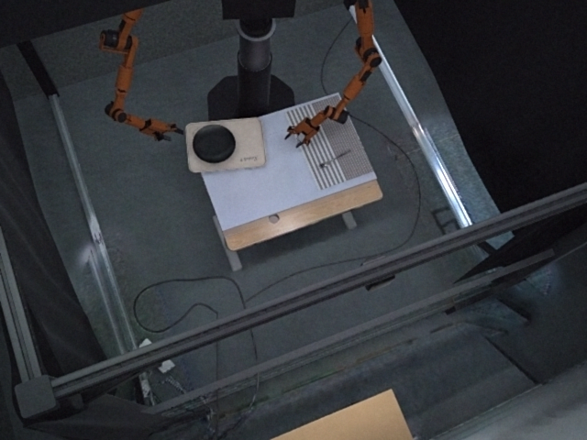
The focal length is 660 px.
Hey, how wide's the black round plate at x=216, y=149? (in m) Format: JSON
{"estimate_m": 0.21}

Tell me the distance from the camera to the black round plate at x=216, y=149. (in m) Format: JSON
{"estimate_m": 3.19}

Can u tell how long the beige rectangular tray at x=243, y=133 is
(in m) Format: JSON
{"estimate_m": 0.37}

Estimate the distance between the camera and the beige rectangular tray at x=243, y=133. (in m) Format: JSON
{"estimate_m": 3.23}

